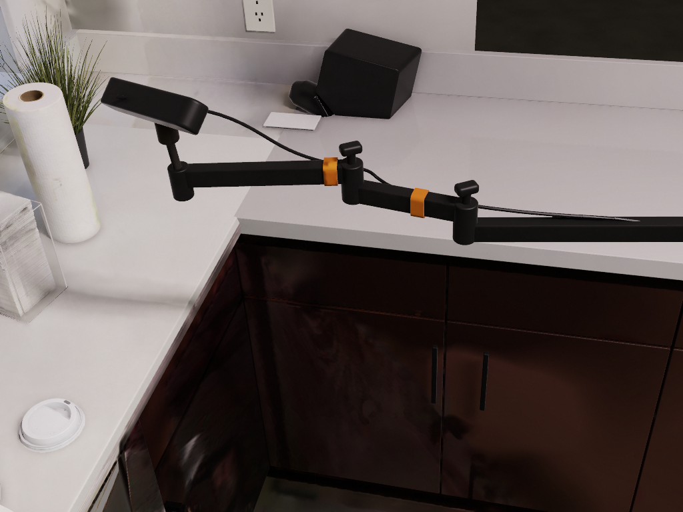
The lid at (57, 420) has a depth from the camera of 1.2 m.
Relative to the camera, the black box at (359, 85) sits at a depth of 1.9 m.
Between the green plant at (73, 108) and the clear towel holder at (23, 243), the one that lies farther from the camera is the green plant.
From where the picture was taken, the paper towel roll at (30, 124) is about 1.4 m away.
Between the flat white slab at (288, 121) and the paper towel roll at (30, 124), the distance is 0.6 m.
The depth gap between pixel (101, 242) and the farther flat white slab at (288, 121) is 0.3 m.
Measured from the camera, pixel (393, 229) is 1.6 m away.
